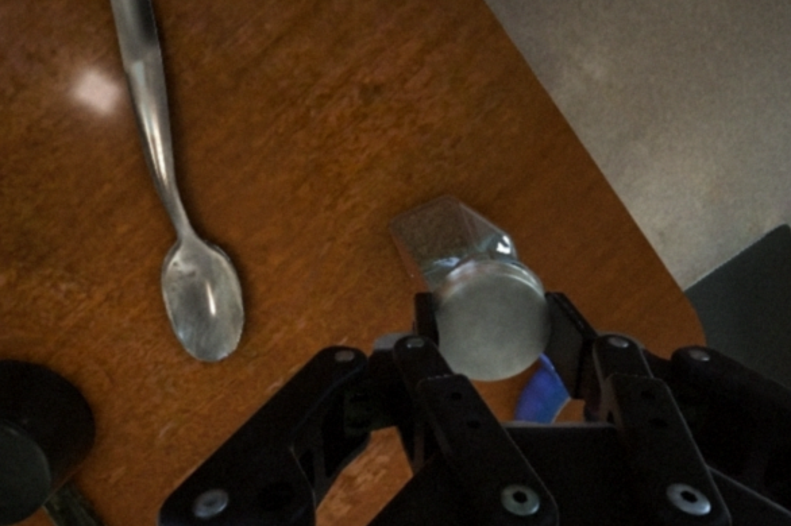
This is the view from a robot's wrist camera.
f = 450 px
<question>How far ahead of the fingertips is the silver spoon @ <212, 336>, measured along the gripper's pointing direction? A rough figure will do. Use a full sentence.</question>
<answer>The silver spoon @ <212, 336> lies ahead of the gripper tips, along the gripper axis, by 3 inches.</answer>
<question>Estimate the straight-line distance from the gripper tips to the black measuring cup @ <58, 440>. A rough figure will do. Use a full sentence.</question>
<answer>The Euclidean distance from the gripper fingertips to the black measuring cup @ <58, 440> is 9 inches.</answer>
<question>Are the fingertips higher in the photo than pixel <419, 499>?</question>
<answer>Yes.</answer>
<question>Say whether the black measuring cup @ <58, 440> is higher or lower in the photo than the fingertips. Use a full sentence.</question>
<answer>The black measuring cup @ <58, 440> is lower in the photo.</answer>
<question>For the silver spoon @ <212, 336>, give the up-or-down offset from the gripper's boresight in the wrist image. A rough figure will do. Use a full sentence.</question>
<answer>Seen from the wrist camera, the silver spoon @ <212, 336> sits off the gripper axis vertically, at 2 inches down.</answer>
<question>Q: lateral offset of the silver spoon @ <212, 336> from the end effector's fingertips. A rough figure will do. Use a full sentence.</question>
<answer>I need to move sideways to line up with the silver spoon @ <212, 336>, and the move is 5 inches left.</answer>
